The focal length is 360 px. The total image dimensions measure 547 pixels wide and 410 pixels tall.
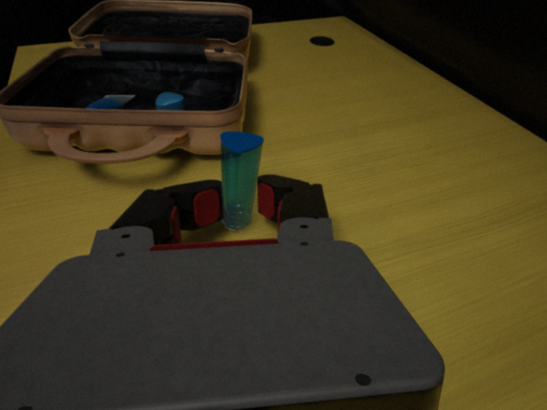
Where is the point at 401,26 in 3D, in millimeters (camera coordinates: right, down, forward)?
(270, -376, 754)

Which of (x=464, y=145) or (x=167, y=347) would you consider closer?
(x=167, y=347)

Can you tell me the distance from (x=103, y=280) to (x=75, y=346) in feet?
0.159

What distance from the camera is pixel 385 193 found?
45.6cm

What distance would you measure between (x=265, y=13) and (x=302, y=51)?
392mm

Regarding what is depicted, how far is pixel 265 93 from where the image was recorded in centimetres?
63.8

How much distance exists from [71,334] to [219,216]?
0.225 meters

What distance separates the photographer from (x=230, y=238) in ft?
1.291

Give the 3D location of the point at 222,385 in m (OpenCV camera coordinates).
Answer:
(-0.017, 0.061, 0.121)

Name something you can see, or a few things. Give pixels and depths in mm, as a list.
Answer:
- blue green bottle (242, 159): 332 mm

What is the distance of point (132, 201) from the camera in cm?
42.9

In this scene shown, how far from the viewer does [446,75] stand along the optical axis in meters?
0.735

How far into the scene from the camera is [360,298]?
0.546 ft

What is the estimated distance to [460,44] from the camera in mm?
606

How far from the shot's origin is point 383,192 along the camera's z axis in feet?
1.503

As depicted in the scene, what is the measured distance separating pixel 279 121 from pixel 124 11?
486 millimetres

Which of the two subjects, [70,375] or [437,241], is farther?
[437,241]

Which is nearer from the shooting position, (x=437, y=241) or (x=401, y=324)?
(x=401, y=324)
